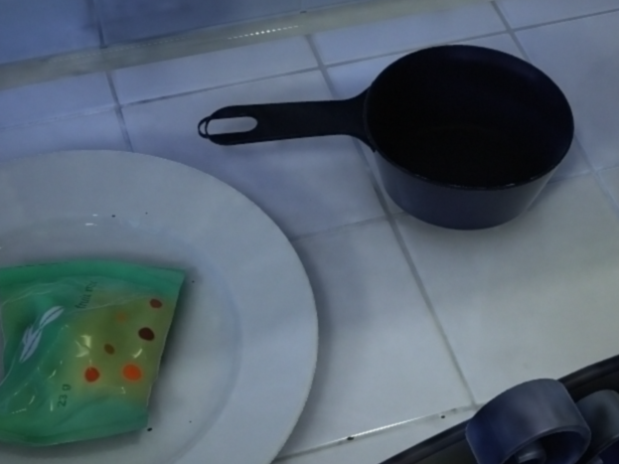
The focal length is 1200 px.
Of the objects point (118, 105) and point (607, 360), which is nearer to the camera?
point (607, 360)

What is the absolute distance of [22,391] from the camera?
0.503 meters

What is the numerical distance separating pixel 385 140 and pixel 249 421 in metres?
0.176

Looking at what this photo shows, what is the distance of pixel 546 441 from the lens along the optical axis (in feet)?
0.886

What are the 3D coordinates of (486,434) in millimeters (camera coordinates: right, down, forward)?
(37, 43, 253)

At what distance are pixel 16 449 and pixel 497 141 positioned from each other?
0.282 metres

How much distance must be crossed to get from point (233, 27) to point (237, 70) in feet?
0.093

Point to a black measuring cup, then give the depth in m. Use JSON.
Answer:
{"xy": [484, 124], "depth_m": 0.624}

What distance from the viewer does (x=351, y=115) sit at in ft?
1.871

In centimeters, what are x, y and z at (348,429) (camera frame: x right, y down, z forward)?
(1.7, 8.5, 51.8)

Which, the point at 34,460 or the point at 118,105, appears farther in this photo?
the point at 118,105

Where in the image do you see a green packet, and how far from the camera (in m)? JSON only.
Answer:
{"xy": [50, 324], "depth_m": 0.508}

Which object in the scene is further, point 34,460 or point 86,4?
point 86,4

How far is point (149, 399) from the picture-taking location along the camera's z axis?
1.697 ft

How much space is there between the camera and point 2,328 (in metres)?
0.530

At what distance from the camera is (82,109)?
0.636 metres

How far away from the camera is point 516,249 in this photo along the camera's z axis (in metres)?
0.580

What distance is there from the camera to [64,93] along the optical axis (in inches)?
25.31

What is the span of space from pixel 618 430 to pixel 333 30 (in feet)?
1.454
